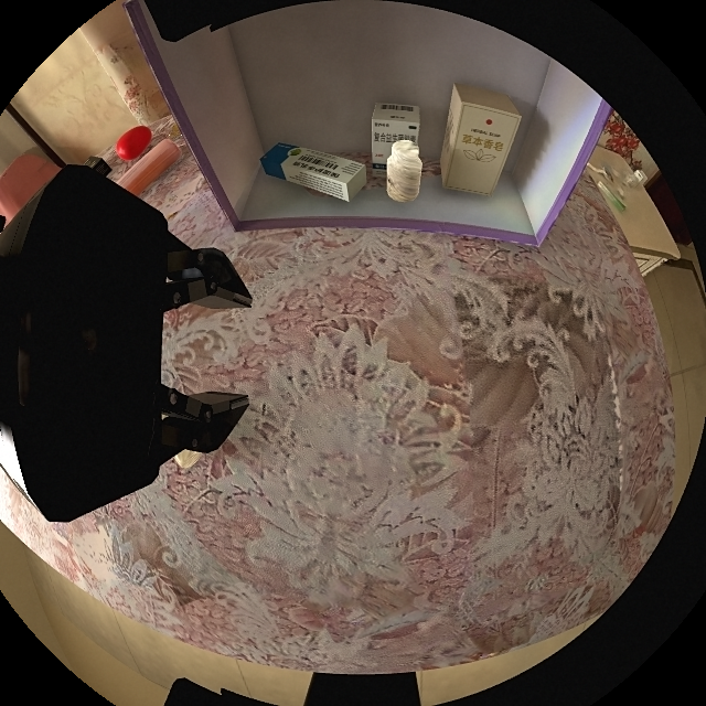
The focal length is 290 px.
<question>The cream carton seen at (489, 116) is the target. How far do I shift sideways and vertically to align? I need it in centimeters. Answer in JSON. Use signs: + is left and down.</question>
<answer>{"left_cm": -17.9, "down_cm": -18.5}</answer>
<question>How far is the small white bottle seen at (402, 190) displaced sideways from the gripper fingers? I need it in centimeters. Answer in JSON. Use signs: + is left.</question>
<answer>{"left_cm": -10.6}</answer>
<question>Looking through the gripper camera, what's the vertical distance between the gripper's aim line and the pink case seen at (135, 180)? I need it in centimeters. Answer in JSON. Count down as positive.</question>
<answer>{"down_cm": -23.6}</answer>
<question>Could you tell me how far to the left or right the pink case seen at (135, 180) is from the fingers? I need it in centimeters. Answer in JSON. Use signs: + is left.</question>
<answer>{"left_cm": 23.7}</answer>
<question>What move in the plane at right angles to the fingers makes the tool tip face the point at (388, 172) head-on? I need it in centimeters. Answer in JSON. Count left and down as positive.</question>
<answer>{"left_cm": -9.5, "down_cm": -15.2}</answer>
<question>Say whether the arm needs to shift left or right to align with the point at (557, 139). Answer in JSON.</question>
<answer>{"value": "right"}</answer>
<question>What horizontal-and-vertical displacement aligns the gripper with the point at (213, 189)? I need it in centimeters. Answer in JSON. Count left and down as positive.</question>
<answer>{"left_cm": 5.2, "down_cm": -13.9}</answer>
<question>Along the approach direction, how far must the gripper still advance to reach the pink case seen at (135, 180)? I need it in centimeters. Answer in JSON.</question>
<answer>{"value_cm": 7.9}</answer>
